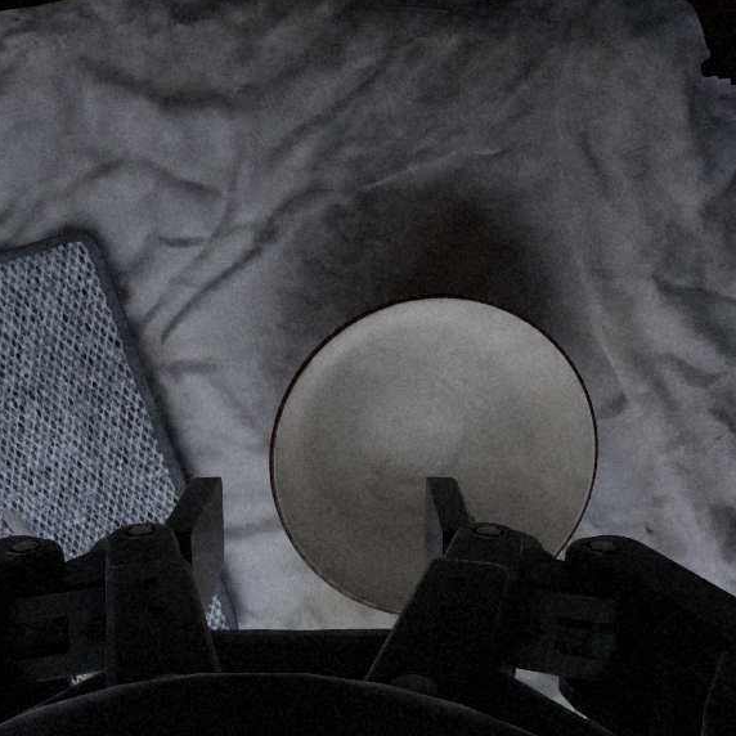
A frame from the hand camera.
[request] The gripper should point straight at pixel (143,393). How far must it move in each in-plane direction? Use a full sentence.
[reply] Move 7.2 cm to the left and 0.7 cm up to align with pixel (143,393).
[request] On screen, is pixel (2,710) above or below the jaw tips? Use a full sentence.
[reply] Pixel (2,710) appears below the jaw tips in the shot.
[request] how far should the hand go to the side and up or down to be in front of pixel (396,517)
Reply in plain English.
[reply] 2.5 cm to the right and 4.2 cm down, then it's aligned.
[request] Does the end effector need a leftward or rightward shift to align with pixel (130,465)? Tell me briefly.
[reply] Confirmed: left.
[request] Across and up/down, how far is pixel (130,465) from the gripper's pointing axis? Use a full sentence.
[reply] The gripper should go 7.8 cm to the left and 2.1 cm down.
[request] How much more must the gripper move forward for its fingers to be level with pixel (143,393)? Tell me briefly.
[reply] It's 11.5 cm.
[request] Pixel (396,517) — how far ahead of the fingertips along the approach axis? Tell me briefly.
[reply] Pixel (396,517): 11.0 cm.
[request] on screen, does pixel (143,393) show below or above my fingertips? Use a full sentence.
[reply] In the picture, pixel (143,393) is above the fingertips.
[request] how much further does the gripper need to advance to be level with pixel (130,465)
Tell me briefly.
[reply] Something like 11.4 cm.
